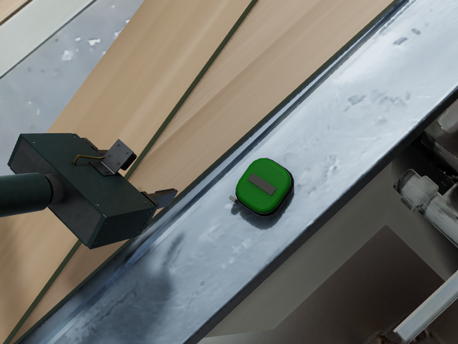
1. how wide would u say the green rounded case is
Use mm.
Something like 67 mm.
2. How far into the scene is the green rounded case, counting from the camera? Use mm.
Roughly 708 mm from the viewpoint.
